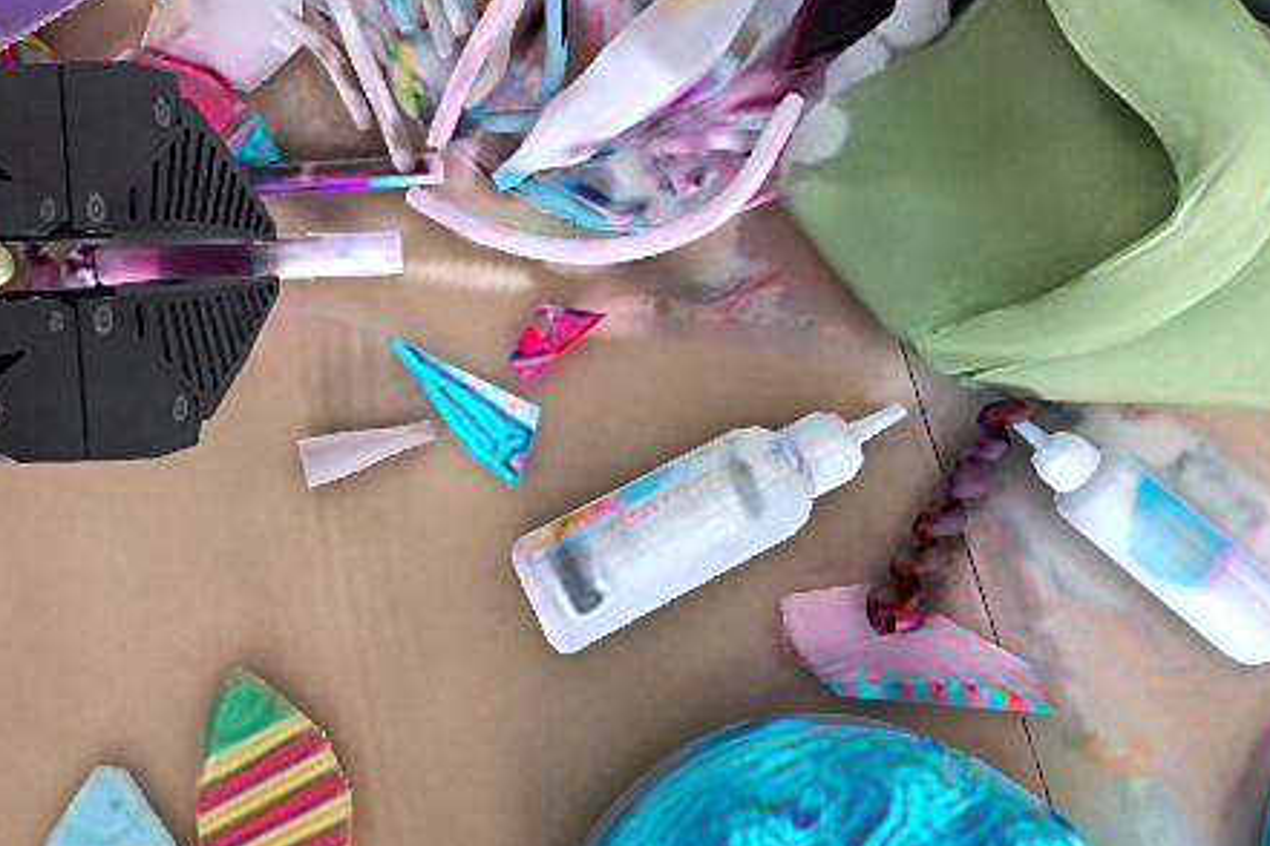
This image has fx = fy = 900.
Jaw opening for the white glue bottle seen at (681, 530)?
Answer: 0.030 m
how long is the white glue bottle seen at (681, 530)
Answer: 0.077 m
